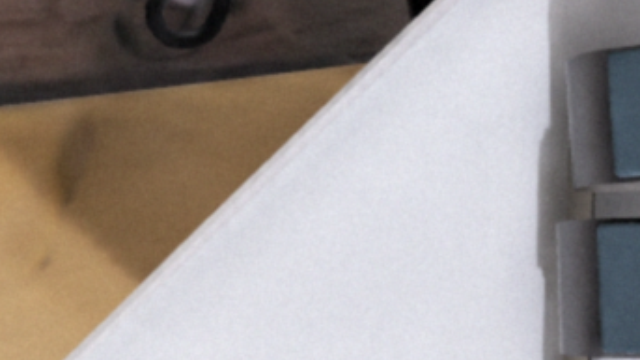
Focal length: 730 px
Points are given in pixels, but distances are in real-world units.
A straight line from the point at (452, 344) to the point at (318, 161) would be 4 centimeters long.
The distance of the point at (471, 209) from the point at (137, 319) is about 6 centimeters.
Judging by eye, the point at (471, 209) is 14 centimeters from the camera.
The camera is separated from the point at (452, 344) by 14 centimeters.
Relative to the camera, the point at (318, 161) sits at a depth of 13 centimeters.
